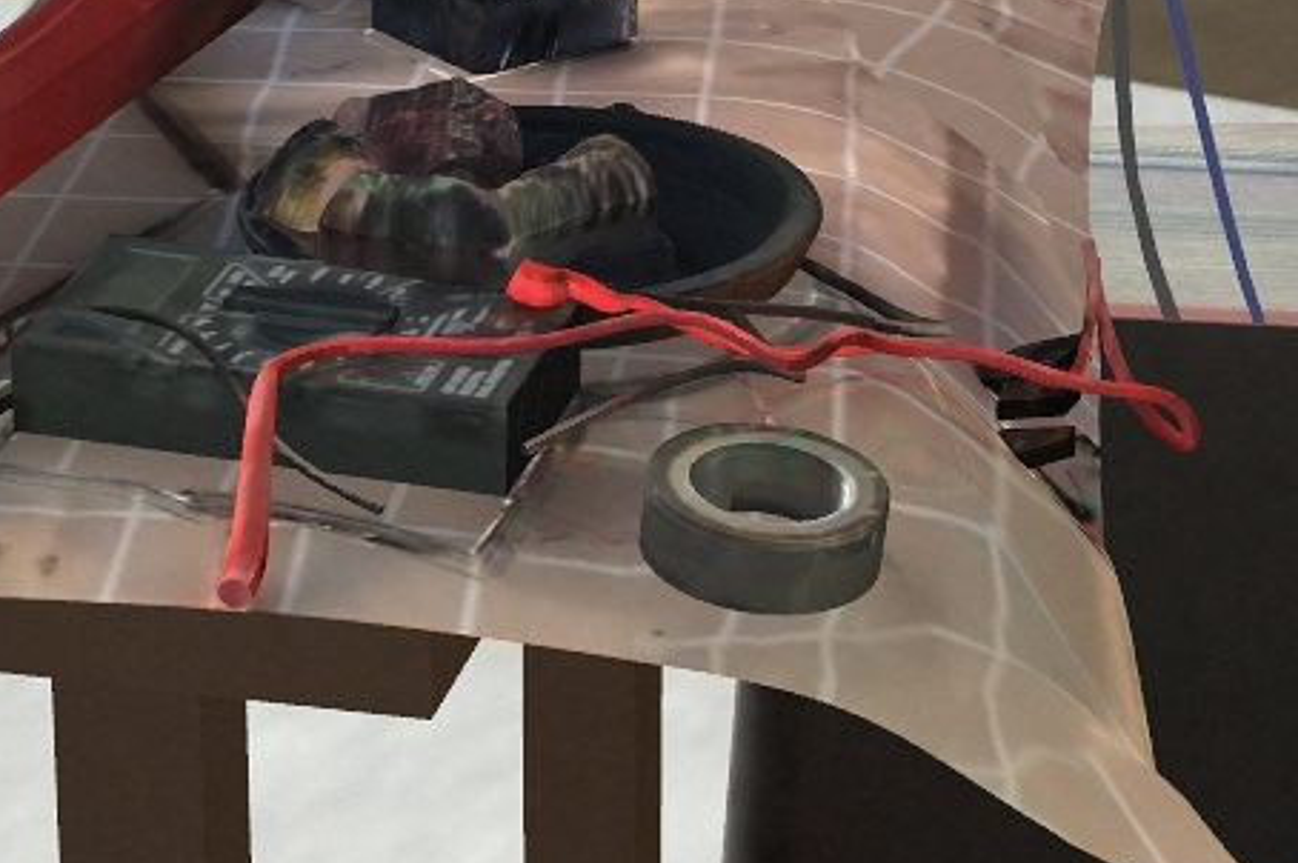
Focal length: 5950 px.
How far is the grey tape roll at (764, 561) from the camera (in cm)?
139.0
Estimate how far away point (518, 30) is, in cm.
167.5
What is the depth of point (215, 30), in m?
1.56
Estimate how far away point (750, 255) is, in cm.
149.7
